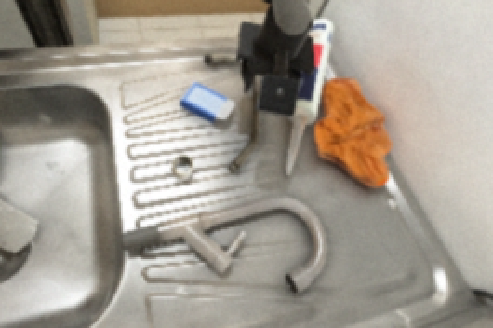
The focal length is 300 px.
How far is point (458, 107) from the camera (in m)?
0.380
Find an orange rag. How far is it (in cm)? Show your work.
Location: (350, 136)
Edges: (314, 132), (386, 132)
Apparent span = 386 - 314 = 72 px
Physical span ≈ 11.2 cm
Distance = focal length × physical span / apparent span = 300 × 11.2 / 72 = 46.7 cm
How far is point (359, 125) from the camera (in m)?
0.472
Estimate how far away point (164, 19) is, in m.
1.811
